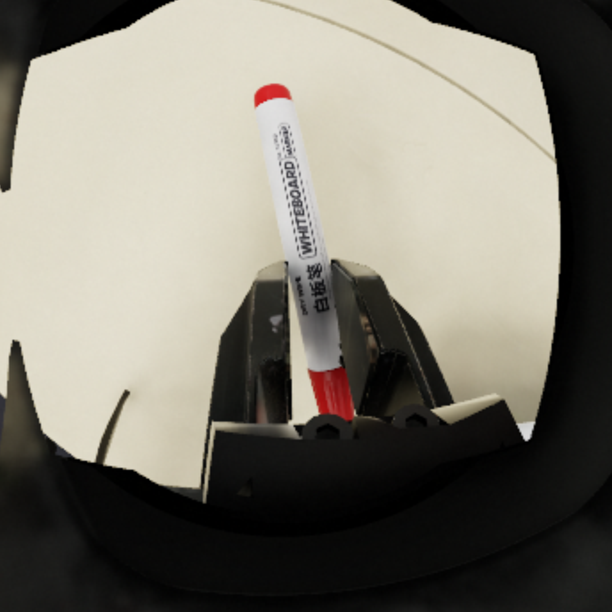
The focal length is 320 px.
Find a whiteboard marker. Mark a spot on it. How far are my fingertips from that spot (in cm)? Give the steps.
Where the fingertips would meet: at (309, 265), depth ≈ 11.1 cm
Whiteboard marker: at (319, 292), depth ≈ 10.4 cm
Forward = object depth - fingertip depth = 10.4 - 11.1 = -0.7 cm
Right of the fingertips ≈ 0.3 cm
Down from the fingertips ≈ 0.9 cm
Distance = √(forward² + right² + down²) = √((-0.7)² + 0.3² + 0.9²) = 1.2 cm
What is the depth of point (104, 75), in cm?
18.3
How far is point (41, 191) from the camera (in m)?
0.188
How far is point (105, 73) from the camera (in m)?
0.183
